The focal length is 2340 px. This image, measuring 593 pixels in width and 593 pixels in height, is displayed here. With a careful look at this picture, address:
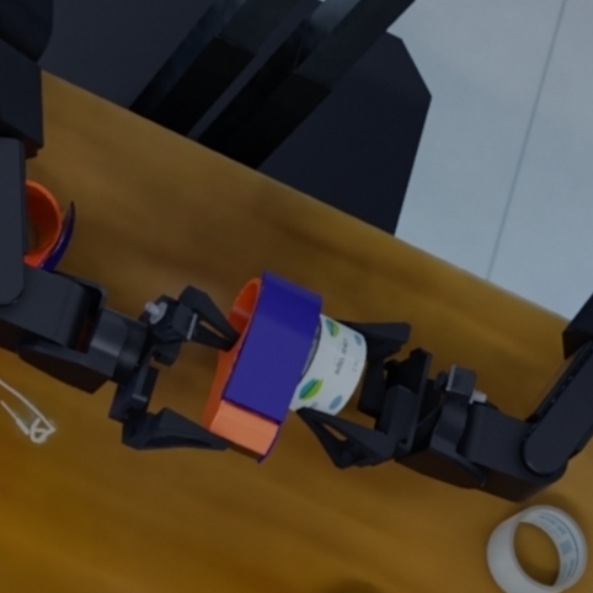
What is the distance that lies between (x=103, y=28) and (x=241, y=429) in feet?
3.375

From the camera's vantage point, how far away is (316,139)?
2.972 meters

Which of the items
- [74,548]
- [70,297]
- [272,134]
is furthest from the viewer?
[272,134]

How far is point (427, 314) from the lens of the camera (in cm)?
233.8

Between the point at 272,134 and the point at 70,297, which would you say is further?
the point at 272,134

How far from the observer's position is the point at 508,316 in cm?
237.5

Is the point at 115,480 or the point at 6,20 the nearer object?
the point at 6,20

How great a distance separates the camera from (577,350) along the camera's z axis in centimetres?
223.7

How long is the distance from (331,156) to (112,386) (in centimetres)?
86.5

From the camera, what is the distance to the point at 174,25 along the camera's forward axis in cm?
294.6

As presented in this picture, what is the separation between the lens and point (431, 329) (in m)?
2.334

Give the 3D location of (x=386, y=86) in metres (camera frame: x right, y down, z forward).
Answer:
(0.116, -0.270, 3.041)

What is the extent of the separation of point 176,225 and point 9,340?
1.118 feet

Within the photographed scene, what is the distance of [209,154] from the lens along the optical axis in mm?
2302

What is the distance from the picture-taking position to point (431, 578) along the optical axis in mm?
2238

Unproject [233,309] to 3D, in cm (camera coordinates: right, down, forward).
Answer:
(-5.6, 1.1, 208.1)

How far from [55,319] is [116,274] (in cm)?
27.5

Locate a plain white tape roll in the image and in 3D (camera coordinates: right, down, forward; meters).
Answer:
(500, 557), at (0.196, 0.251, 2.247)
